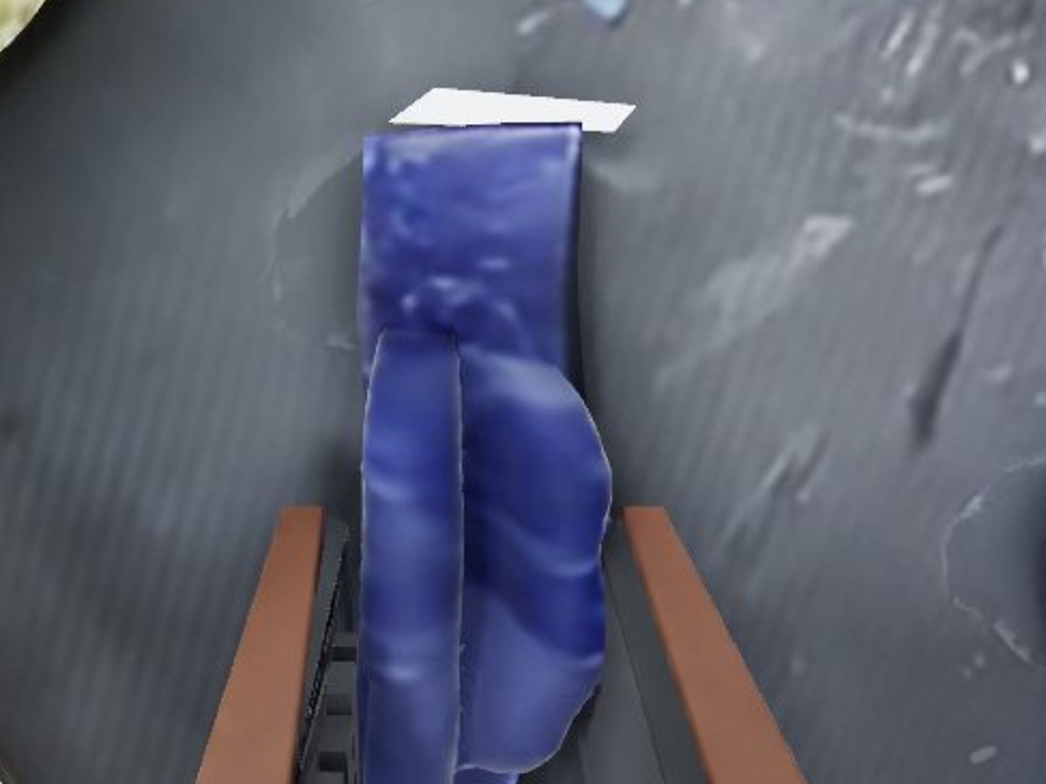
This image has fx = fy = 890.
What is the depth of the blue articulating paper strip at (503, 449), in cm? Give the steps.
Real size ≈ 2.3 cm
Opposite edges: (363, 442), (605, 455)
Size in the image = √((605 − 363)² + (455 − 442)²) = 242 px
Depth = focal length × real size ÷ size in the image = 890 × 2.3 ÷ 242 = 8.5 cm
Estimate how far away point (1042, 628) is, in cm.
11.1
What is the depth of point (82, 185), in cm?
10.2
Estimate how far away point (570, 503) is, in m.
0.08
